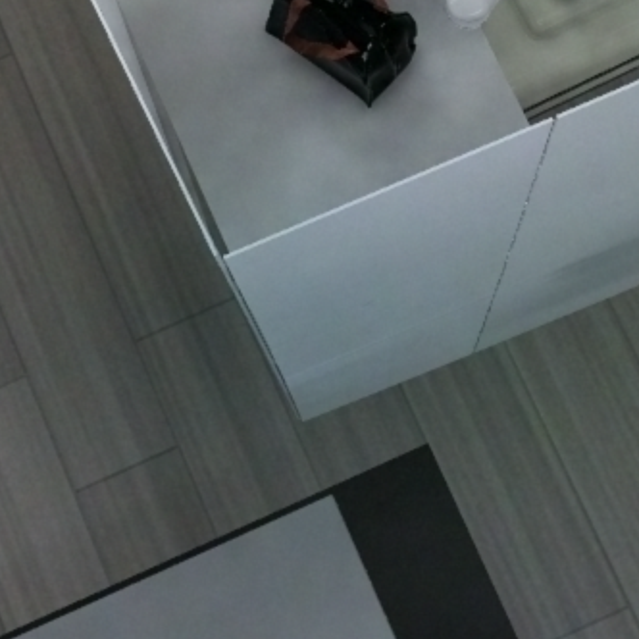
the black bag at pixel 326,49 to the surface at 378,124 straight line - 0.20 m
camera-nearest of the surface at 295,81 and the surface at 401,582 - the surface at 295,81
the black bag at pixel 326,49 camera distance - 2.81 m
